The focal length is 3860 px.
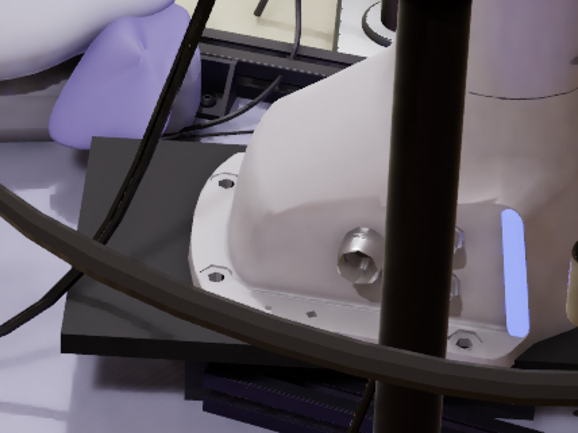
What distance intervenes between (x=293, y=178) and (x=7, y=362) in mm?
196

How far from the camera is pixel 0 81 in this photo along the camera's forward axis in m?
2.13

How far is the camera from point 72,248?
4.286ft

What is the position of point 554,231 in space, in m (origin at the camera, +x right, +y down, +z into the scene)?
(0.131, 0.007, 1.911)

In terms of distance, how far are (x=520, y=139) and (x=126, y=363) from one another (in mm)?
262

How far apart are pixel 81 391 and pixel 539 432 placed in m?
0.24

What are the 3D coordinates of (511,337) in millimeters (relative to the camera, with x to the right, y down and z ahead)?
(111, 61, 1928)

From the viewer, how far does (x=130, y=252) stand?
198.5cm

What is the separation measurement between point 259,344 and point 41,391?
71.8 centimetres

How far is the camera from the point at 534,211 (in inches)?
74.55

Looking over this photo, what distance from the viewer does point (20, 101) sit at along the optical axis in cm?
214.1

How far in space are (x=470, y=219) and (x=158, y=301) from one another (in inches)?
24.39

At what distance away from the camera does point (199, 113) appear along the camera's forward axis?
218.4 centimetres

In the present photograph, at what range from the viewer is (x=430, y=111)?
157.6 cm

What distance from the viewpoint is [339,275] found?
1.94m

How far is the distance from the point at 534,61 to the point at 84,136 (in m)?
0.33

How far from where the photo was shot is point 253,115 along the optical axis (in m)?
2.19

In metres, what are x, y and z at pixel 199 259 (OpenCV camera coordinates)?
(-0.046, 0.022, 1.969)
